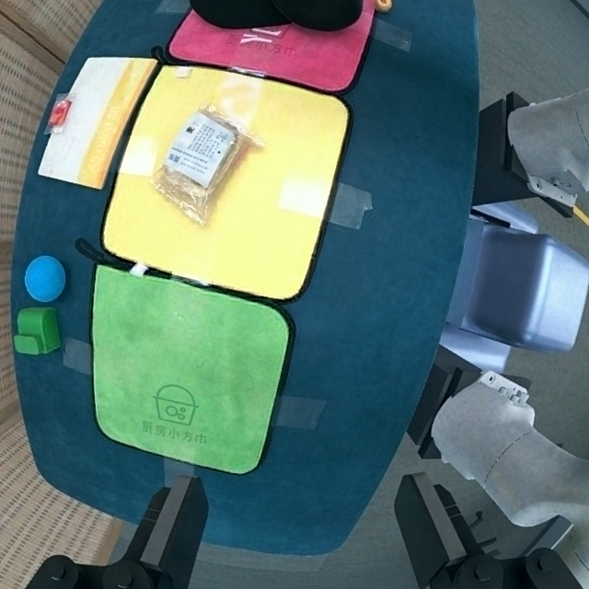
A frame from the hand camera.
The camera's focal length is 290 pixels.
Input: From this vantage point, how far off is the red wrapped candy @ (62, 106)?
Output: ~27.3 cm.
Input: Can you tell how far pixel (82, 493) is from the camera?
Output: ~39.8 cm.
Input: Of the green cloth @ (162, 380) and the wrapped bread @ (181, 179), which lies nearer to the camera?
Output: The wrapped bread.
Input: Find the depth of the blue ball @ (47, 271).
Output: ~28.3 cm.
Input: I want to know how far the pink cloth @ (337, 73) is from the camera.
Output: ~31.8 cm.
